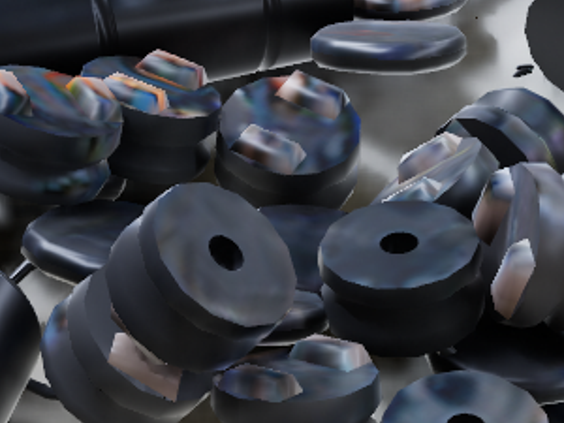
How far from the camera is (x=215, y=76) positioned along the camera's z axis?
31.1 centimetres

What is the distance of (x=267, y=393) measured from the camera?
0.794ft

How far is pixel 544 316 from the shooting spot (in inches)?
10.05

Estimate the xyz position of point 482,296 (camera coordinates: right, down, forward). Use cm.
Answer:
(2.5, 1.1, 26.0)

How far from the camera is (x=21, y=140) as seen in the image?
0.268 metres

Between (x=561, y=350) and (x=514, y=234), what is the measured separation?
0.016 metres

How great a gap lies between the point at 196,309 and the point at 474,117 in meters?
0.066

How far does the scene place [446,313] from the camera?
255mm

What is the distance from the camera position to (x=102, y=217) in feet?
0.903

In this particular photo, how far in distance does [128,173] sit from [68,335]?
0.141ft

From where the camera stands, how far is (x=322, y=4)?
0.310 metres

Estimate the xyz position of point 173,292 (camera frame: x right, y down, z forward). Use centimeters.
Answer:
(-1.2, 0.9, 23.3)

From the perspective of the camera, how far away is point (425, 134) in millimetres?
311

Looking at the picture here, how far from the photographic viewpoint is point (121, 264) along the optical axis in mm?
239

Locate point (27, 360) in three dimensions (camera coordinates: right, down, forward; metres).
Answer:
(-0.031, 0.018, 0.252)
